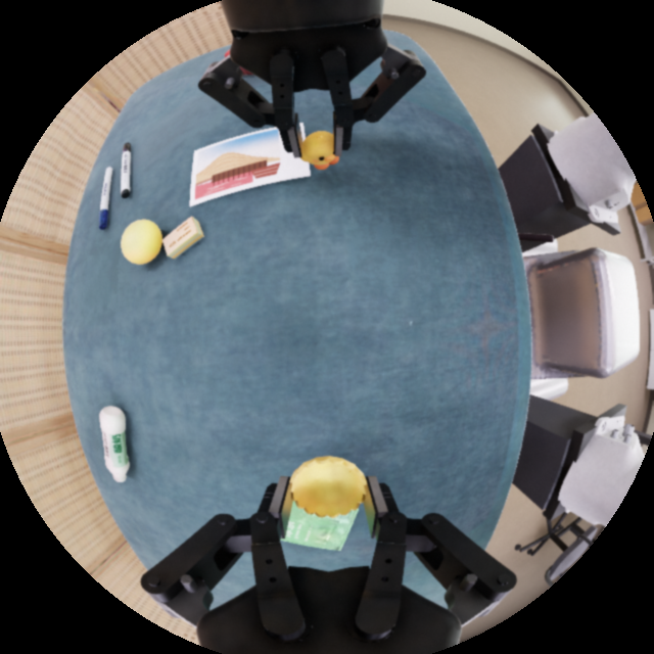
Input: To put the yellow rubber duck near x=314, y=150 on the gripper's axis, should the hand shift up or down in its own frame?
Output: up
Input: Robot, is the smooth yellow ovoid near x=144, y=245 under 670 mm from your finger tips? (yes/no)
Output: yes
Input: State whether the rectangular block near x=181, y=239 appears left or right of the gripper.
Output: left
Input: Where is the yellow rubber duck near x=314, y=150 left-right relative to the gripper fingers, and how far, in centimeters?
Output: left by 1 cm
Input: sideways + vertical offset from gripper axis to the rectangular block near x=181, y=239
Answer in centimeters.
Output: left by 15 cm, up by 19 cm
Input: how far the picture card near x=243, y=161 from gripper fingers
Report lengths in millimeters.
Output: 316 mm
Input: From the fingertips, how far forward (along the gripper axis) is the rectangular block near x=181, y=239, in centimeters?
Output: 8 cm
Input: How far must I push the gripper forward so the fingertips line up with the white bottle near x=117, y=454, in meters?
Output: 0.07 m
